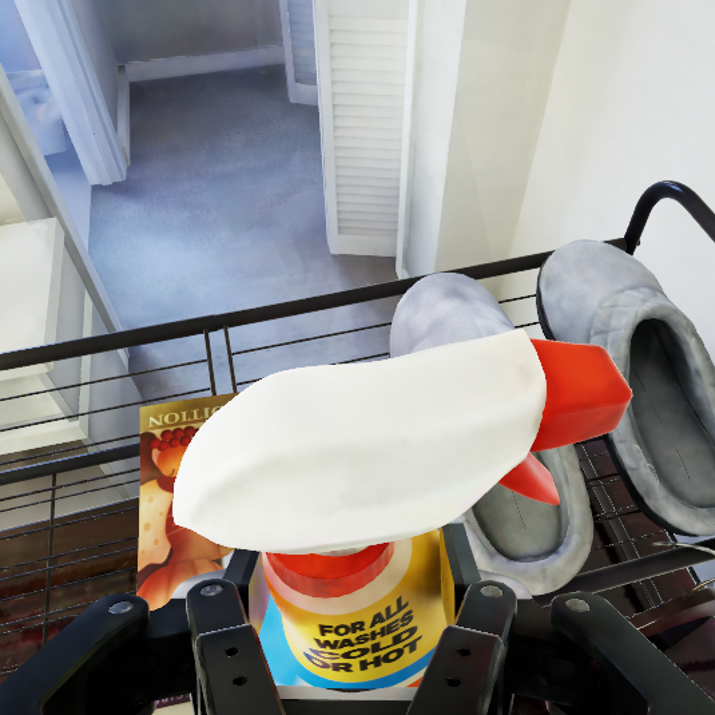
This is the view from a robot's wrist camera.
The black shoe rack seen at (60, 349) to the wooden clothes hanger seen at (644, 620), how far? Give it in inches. ~20.0 in
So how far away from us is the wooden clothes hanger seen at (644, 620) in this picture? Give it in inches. Looks like 19.3 in.
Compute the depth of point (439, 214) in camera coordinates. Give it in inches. 61.4 in, roughly.
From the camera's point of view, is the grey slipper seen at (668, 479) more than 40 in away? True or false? false
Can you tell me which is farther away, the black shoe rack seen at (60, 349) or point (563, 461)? The black shoe rack seen at (60, 349) is the farther one.
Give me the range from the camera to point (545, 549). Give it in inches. I'd say 16.2 in.
